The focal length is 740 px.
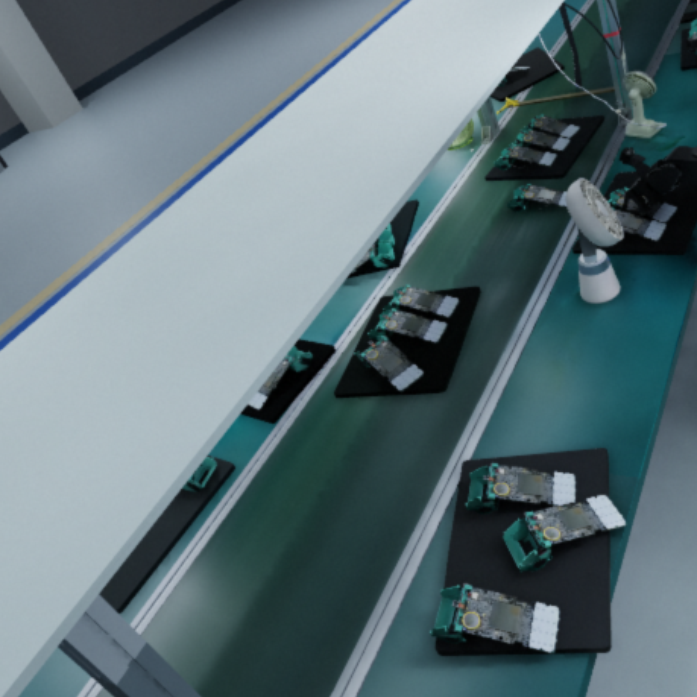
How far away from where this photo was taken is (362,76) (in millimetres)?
1568

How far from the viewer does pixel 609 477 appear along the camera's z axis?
117.5 centimetres

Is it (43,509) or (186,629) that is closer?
(43,509)

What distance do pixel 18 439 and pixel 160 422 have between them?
0.20 meters

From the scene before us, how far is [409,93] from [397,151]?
0.26 metres

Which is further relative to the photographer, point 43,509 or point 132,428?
point 132,428

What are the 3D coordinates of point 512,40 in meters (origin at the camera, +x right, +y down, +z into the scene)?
(0.321, -0.604, 1.394)

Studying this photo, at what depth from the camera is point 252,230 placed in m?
1.14

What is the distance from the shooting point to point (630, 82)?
191.8 cm

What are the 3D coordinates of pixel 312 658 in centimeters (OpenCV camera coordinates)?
(-4.9, 46.4, 115.7)

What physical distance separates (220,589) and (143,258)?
1.911 feet

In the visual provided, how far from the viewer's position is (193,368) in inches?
34.90

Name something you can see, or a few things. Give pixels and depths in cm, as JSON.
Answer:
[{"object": "desk fan", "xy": [594, 219], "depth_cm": 136.7}, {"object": "circuit board", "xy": [558, 483], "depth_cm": 117.5}]

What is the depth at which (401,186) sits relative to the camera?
1061 millimetres

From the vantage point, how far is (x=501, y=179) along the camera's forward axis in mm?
2117

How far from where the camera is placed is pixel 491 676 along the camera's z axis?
1.01 m

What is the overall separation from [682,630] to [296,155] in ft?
4.39
